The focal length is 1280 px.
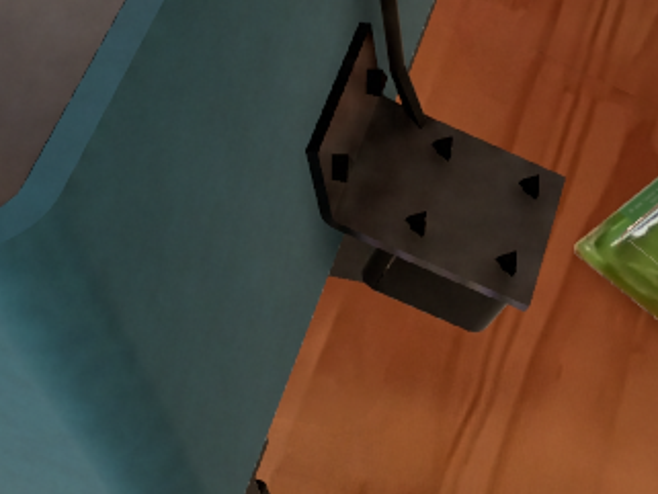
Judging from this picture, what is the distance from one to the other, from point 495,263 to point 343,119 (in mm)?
34

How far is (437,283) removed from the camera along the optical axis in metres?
0.215

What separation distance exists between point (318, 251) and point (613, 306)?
402 millimetres

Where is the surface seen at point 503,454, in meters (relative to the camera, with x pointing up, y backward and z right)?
(-0.087, -0.539, 0.073)

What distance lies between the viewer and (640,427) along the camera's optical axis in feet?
1.794

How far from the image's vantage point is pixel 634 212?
616 mm

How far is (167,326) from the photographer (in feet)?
0.502

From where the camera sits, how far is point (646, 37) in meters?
0.690

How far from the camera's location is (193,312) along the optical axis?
16.0cm

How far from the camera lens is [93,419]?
14.8 centimetres

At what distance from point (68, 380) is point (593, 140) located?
0.534 meters

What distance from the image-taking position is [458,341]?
0.573 metres

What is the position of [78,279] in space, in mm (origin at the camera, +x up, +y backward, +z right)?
(-3, -131, -26)

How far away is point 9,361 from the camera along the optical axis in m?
0.139

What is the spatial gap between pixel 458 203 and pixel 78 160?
9.7cm

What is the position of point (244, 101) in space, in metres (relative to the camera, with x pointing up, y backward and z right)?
(0.019, -0.164, -0.011)
